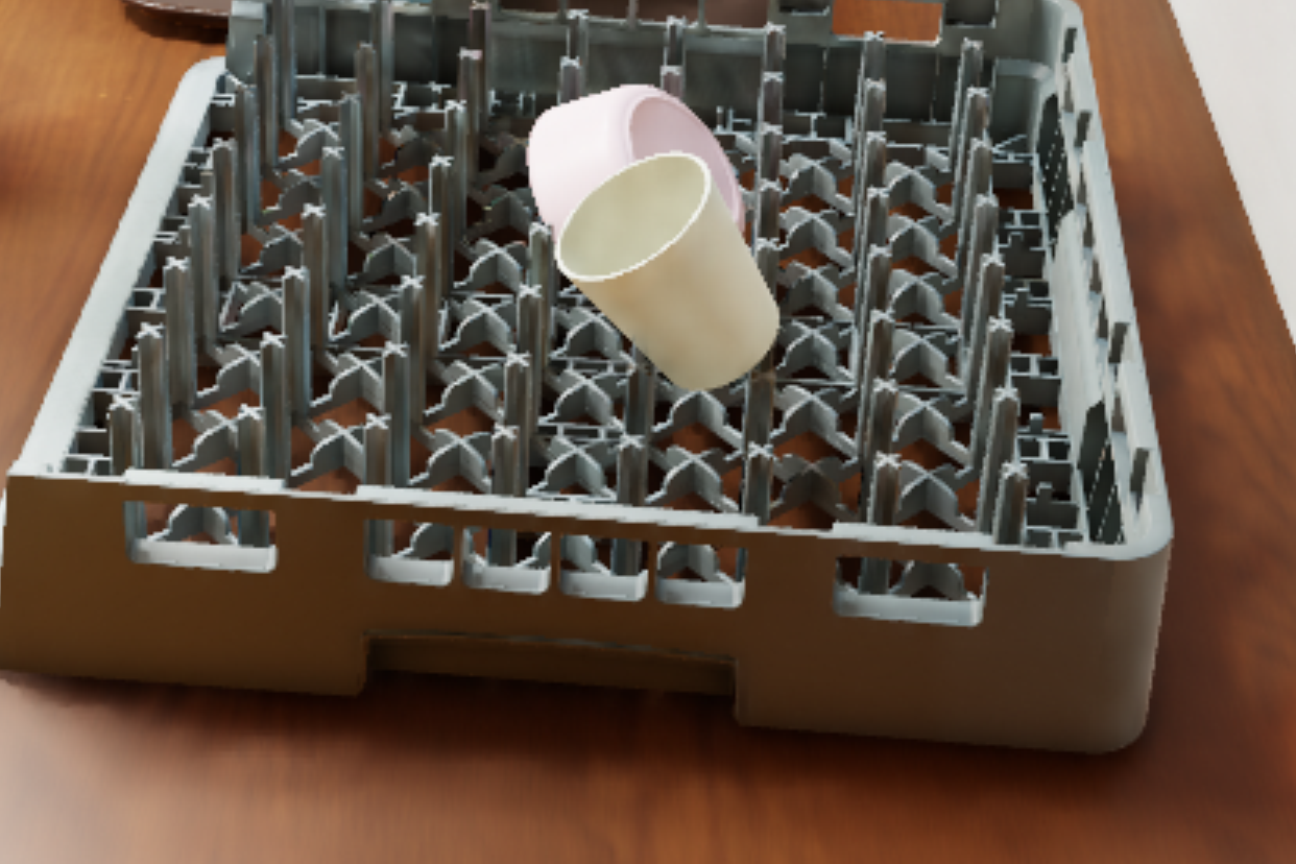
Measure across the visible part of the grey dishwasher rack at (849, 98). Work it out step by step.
Actual span ≈ 50.8 cm
Opposite edges: (91, 296), (1145, 376)
Span in pixels = √((1145 − 91)² + (376 − 296)²) = 1057 px
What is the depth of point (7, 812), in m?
1.034
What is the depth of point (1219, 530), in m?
1.230
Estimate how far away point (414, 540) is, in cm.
115.3
